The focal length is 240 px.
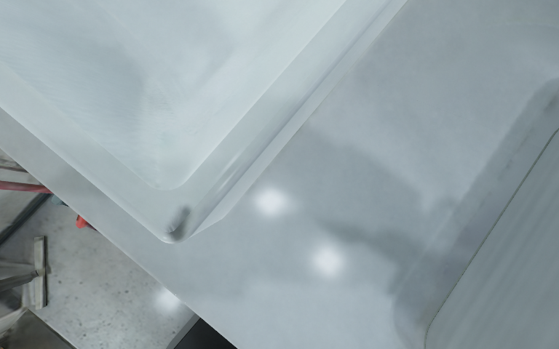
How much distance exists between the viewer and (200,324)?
74.8 cm

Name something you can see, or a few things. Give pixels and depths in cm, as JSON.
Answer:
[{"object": "red broom", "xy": [9, 186], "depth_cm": 58.8}, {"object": "floor squeegee", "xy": [41, 299], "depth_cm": 90.5}]

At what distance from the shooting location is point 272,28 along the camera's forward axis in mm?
178

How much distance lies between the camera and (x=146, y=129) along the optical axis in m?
0.151

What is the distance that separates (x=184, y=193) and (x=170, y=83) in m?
0.135

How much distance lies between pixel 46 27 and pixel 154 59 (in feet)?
0.230

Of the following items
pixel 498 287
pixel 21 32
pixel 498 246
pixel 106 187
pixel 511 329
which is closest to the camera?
pixel 106 187

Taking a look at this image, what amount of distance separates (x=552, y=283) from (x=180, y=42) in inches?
14.57

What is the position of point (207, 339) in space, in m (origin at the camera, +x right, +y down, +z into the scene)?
(-0.225, 0.520, 0.745)

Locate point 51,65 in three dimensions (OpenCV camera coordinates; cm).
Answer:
(-13.0, -6.2, 13.5)

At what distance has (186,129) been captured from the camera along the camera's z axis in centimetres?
16.1

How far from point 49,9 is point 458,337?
459 millimetres

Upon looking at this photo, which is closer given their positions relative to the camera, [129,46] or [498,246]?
[129,46]

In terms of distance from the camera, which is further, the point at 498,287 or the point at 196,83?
the point at 498,287

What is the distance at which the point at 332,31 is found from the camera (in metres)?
0.118

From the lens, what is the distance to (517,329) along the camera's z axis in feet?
0.617

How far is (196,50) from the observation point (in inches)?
8.11

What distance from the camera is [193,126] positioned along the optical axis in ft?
0.524
